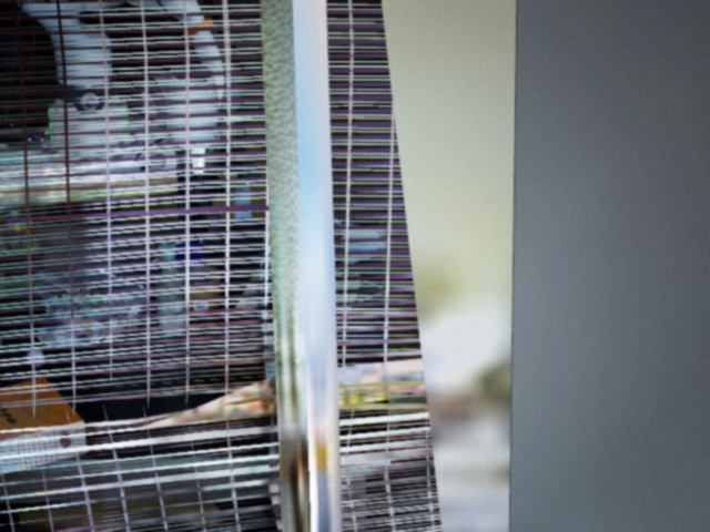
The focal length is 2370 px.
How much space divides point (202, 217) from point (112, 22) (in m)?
1.109

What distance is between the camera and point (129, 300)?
13.628 feet

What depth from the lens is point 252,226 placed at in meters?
4.578

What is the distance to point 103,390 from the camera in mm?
3953

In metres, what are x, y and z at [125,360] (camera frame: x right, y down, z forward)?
(-0.392, 0.162, 4.054)

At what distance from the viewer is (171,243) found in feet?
13.399

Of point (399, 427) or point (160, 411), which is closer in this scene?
point (160, 411)

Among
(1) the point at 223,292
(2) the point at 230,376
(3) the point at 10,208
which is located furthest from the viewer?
(3) the point at 10,208

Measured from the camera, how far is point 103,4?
4.583 meters

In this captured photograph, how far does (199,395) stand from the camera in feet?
12.902

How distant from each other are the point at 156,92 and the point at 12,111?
915mm

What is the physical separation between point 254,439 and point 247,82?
1.481 meters

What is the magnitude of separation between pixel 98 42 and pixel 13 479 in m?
1.103

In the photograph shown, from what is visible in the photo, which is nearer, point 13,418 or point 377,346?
point 13,418

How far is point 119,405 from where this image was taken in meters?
3.905

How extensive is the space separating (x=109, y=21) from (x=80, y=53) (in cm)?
56.8

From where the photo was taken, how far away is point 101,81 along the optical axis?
4.628 m

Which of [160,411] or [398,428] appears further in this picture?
[398,428]

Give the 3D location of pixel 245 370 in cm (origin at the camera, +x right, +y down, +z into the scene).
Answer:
(-18.5, 17.7, 401.2)

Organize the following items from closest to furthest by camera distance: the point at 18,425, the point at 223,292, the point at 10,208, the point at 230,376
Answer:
the point at 18,425, the point at 230,376, the point at 223,292, the point at 10,208

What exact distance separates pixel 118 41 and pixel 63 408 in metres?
1.569

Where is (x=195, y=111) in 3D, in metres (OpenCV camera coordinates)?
(-0.274, -0.266, 4.078)

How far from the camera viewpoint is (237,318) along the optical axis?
4200 millimetres
